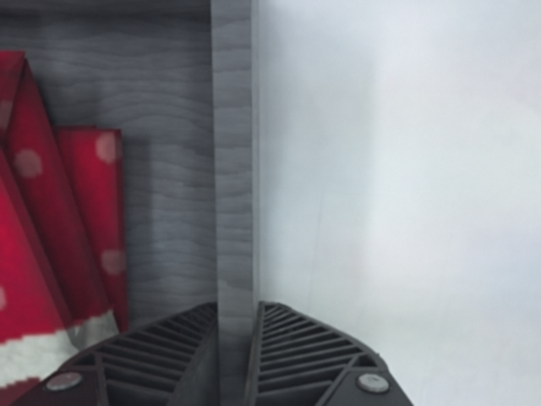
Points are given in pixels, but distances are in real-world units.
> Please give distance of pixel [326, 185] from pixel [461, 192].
4.8 centimetres
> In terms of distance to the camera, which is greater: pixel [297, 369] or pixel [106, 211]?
pixel [106, 211]
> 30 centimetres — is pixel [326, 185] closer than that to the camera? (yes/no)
yes
